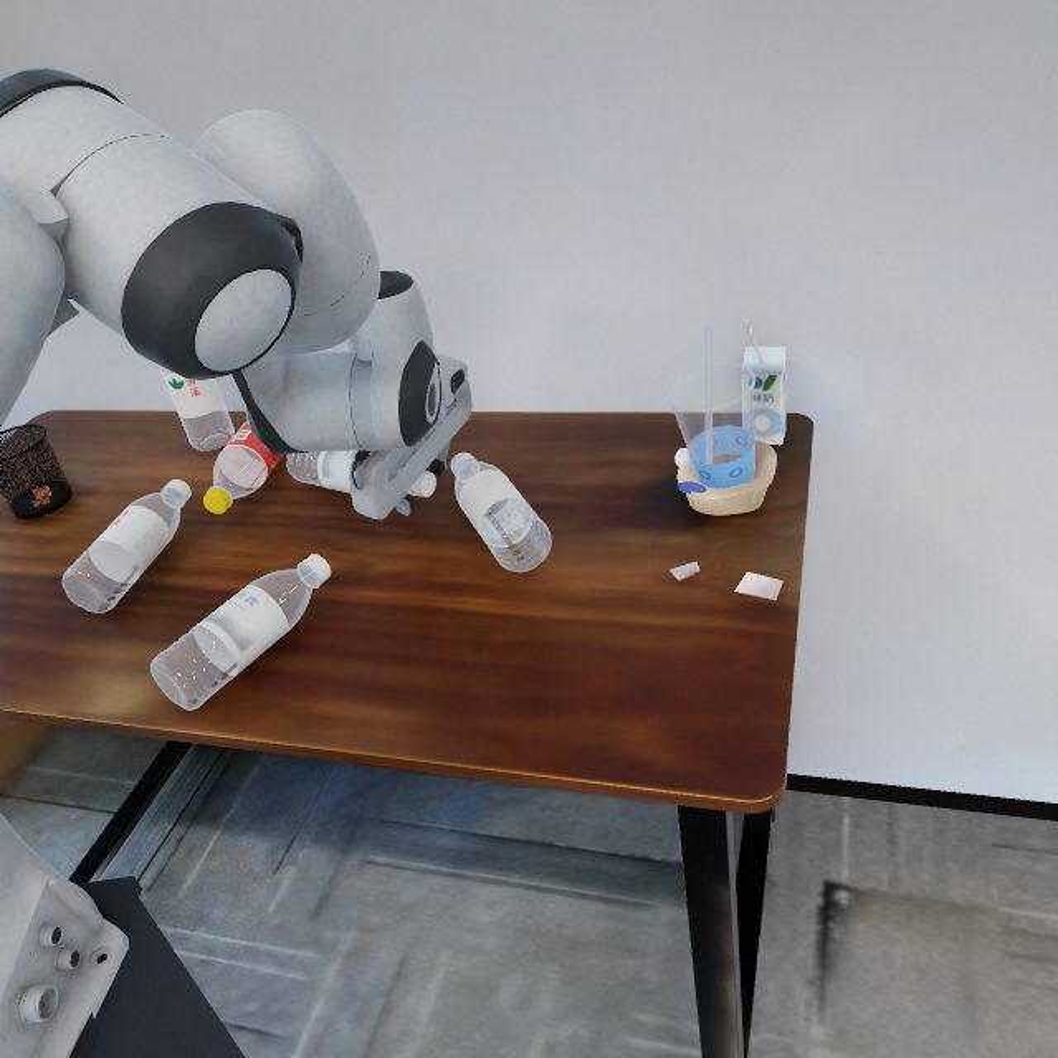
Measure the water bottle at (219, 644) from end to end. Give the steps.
Physical span ≈ 19.3 cm
Edges: (164, 692), (312, 567)
Span in the image = √((312 − 164)² + (692 − 567)²) = 194 px
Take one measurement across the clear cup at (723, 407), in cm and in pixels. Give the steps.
Physical span ≈ 8.4 cm
Edges: (673, 407), (753, 407)
Span in the image = 753 − 673 = 80 px
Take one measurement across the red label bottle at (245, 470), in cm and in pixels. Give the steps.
Physical span ≈ 6.4 cm
Edges: (221, 451), (262, 483)
Span in the image = √((262 − 221)² + (483 − 451)²) = 52 px
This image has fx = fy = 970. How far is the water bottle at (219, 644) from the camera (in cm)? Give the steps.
Depth = focal length × physical span ÷ span in the image = 970 × 19.3 ÷ 194 = 96.5 cm
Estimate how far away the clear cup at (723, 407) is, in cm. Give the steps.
Depth = focal length × physical span ÷ span in the image = 970 × 8.4 ÷ 80 = 101.8 cm
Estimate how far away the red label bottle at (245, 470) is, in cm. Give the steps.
Depth = focal length × physical span ÷ span in the image = 970 × 6.4 ÷ 52 = 119.4 cm
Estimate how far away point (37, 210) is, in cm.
50.4
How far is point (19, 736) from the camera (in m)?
1.97
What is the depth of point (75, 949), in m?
0.70
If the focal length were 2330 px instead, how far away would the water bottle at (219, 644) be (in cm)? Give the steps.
Depth = focal length × physical span ÷ span in the image = 2330 × 19.3 ÷ 194 = 231.8 cm
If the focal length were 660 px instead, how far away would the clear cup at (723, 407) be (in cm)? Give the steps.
Depth = focal length × physical span ÷ span in the image = 660 × 8.4 ÷ 80 = 69.3 cm
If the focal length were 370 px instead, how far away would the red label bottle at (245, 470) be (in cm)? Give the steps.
Depth = focal length × physical span ÷ span in the image = 370 × 6.4 ÷ 52 = 45.5 cm
